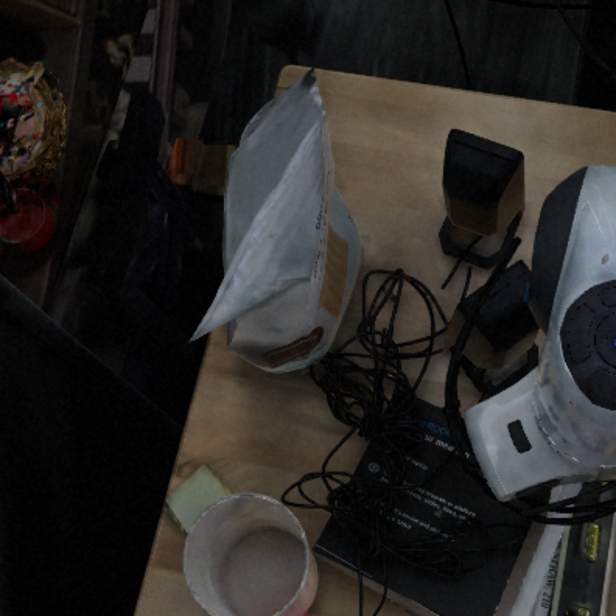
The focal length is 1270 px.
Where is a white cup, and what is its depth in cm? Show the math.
Position in the image: (251, 563)
Edge pixels: (182, 561), (315, 561)
Span in the image = 315 − 182 = 133 px
Real span ≈ 10.8 cm
Distance = focal length × real span / span in the image = 1270 × 10.8 / 133 = 103.1 cm
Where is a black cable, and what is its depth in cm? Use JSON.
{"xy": [375, 423], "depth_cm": 106.0}
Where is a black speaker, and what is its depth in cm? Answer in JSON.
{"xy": [473, 175], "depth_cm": 102.5}
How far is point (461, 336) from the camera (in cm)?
91.2
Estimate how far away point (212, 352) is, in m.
1.17
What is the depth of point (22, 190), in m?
1.48
